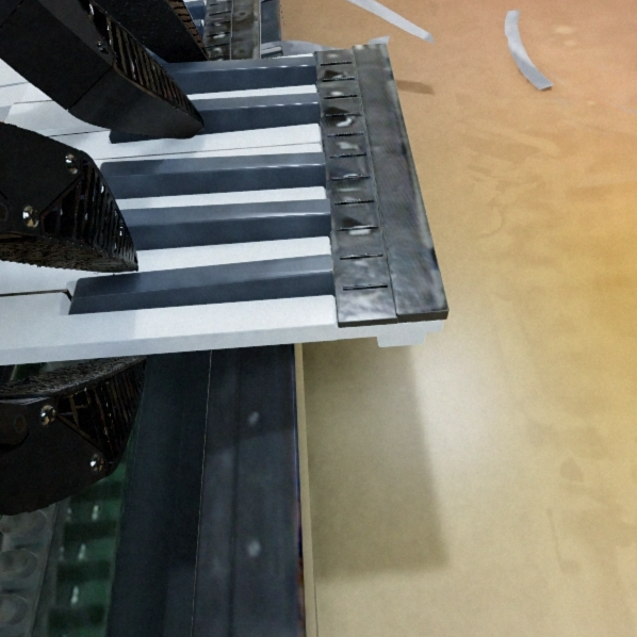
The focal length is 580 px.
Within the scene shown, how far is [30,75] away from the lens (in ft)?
0.652

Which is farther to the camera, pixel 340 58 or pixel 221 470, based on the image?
pixel 340 58

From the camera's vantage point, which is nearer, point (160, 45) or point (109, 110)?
point (109, 110)

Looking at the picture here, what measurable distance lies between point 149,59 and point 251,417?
140 mm

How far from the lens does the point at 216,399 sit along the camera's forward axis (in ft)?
0.714

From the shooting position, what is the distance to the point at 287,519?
7.17 inches

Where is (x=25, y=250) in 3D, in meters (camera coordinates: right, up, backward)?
(-0.073, 0.017, -0.145)

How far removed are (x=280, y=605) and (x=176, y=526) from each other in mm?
81

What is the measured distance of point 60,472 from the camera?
133mm

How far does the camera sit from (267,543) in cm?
17.9

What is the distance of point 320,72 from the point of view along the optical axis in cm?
27.2

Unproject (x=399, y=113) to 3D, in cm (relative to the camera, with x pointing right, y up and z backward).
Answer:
(3.5, 8.7, -24.7)

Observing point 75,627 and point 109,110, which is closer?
point 75,627

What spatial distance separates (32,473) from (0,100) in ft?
0.993

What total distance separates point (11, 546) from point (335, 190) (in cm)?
17.0

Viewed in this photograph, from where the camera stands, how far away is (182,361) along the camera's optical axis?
0.279 m

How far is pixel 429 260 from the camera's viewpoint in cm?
19.7
